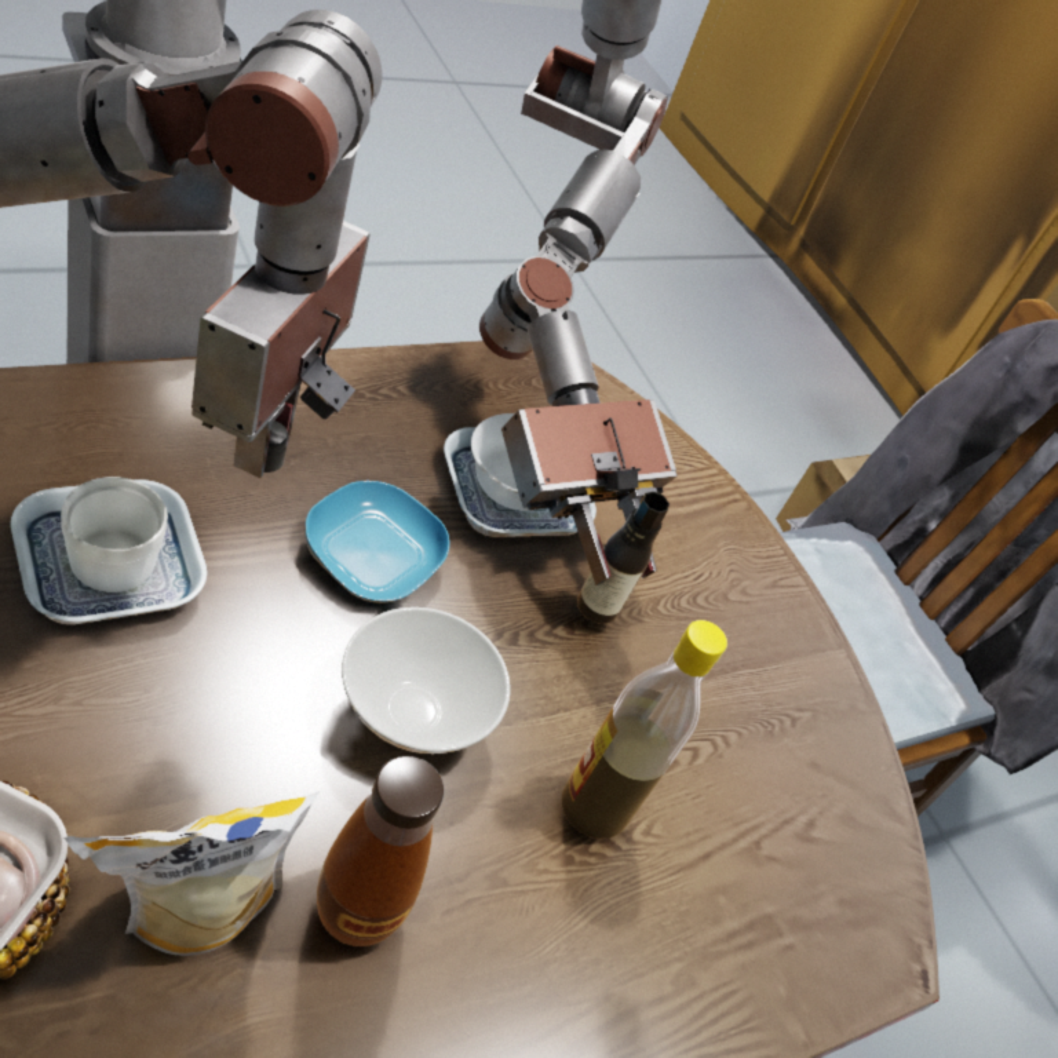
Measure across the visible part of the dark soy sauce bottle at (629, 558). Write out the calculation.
Actual size ≈ 4.3 cm
Opposite edges: (604, 545), (645, 567)
Size in pixels = √((645 - 604)² + (567 - 545)²) = 47 px
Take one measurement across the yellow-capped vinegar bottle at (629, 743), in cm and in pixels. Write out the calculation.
Actual size ≈ 6.1 cm
Opposite edges: (602, 725), (667, 768)
Size in pixels = √((667 - 602)² + (768 - 725)²) = 78 px
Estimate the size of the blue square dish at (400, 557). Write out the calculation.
Actual size ≈ 12.9 cm
Opposite edges: (330, 493), (421, 584)
Size in pixels = √((421 - 330)² + (584 - 493)²) = 129 px
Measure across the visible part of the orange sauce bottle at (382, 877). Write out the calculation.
Actual size ≈ 7.0 cm
Opposite edges: (328, 855), (418, 893)
Size in pixels = √((418 - 328)² + (893 - 855)²) = 98 px
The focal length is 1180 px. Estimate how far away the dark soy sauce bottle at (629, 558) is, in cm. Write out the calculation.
Distance = focal length × actual size / size in pixels = 1180 × 4.3 / 47 = 108.0 cm
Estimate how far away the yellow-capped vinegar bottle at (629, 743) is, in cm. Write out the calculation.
Distance = focal length × actual size / size in pixels = 1180 × 6.1 / 78 = 92.3 cm
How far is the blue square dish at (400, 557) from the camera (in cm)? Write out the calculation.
Distance = focal length × actual size / size in pixels = 1180 × 12.9 / 129 = 118.0 cm
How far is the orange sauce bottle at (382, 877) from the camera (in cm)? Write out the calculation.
Distance = focal length × actual size / size in pixels = 1180 × 7.0 / 98 = 84.3 cm
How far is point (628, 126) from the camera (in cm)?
135.8
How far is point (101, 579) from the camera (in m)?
1.006
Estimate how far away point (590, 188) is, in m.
1.264
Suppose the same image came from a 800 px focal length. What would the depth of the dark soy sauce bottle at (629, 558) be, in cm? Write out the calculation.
Distance = focal length × actual size / size in pixels = 800 × 4.3 / 47 = 73.2 cm
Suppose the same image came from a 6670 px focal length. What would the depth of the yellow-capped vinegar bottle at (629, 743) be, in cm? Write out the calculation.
Distance = focal length × actual size / size in pixels = 6670 × 6.1 / 78 = 521.6 cm
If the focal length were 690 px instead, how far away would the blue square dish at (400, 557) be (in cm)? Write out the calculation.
Distance = focal length × actual size / size in pixels = 690 × 12.9 / 129 = 69.0 cm
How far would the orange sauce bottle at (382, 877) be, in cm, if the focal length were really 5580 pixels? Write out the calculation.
Distance = focal length × actual size / size in pixels = 5580 × 7.0 / 98 = 398.6 cm
